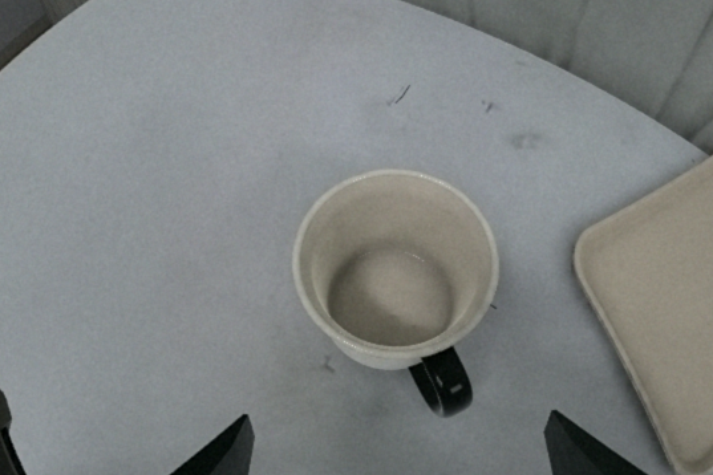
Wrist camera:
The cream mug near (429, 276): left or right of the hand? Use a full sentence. Aligning the TCP with the cream mug near (429, 276) requires a shift to the right.
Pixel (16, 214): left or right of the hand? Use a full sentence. Aligning the TCP with pixel (16, 214) requires a shift to the left.
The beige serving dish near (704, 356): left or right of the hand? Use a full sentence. Aligning the TCP with the beige serving dish near (704, 356) requires a shift to the right.
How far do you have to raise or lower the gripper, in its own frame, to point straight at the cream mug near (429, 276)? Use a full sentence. The TCP, moving up or down in gripper coordinates to center on the cream mug near (429, 276), needs to go 1.0 centimeters down.
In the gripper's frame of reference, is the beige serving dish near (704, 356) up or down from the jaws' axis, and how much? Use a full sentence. The gripper's vertical error to the beige serving dish near (704, 356), expressed in its own frame, is 6.2 centimeters down.
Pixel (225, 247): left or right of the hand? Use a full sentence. Aligning the TCP with pixel (225, 247) requires a shift to the left.
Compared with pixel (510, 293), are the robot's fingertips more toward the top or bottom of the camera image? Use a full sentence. The robot's fingertips are closer to the bottom edge than pixel (510, 293).
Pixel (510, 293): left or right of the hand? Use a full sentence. Aligning the TCP with pixel (510, 293) requires a shift to the right.
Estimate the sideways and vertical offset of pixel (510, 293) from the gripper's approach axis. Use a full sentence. To line the gripper up with pixel (510, 293) in its own frame, it should move 6.8 centimeters right and 2.2 centimeters down.
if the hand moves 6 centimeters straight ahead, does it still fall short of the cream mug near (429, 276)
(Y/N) Y
